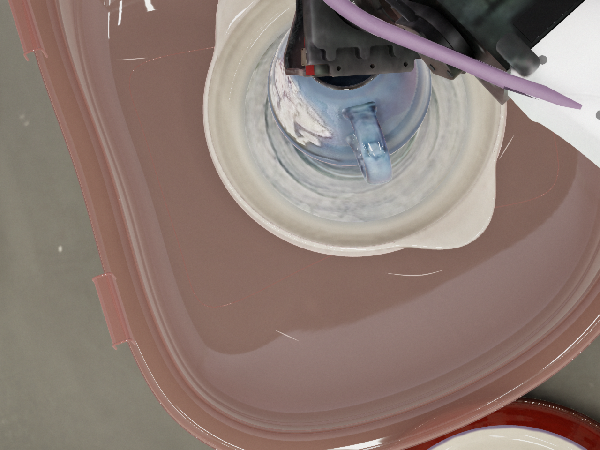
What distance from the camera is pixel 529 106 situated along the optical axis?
3.304 feet

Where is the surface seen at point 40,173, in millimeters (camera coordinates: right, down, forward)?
(-165, -33, 1405)

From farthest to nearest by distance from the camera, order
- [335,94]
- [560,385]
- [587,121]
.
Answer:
[560,385], [335,94], [587,121]

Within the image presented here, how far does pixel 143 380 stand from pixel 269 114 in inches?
7.24

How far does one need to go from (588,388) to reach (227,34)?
31.2 cm

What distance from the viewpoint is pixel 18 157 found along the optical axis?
140.8 centimetres

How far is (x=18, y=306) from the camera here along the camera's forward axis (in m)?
1.39

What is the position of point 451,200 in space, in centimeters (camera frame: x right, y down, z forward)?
(9.3, -1.5, 136.8)

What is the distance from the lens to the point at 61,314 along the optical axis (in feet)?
4.54

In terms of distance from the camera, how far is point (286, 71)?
1.25 m

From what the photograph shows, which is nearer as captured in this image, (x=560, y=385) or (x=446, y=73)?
(x=446, y=73)

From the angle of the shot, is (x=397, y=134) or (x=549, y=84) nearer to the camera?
(x=549, y=84)

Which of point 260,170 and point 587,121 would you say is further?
point 260,170

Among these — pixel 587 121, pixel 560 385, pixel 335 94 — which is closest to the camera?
pixel 587 121

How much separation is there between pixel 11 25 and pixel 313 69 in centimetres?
32.6

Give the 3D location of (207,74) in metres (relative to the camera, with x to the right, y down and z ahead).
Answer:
(-0.057, -0.093, 1.376)

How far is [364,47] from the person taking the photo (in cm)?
116.6

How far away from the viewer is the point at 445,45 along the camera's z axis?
1.00 metres

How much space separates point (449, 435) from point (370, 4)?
33.0 cm

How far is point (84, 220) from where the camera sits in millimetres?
1397

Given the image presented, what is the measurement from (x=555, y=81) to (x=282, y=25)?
44.1cm

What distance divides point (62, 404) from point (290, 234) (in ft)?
0.58

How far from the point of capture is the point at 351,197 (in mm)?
1375
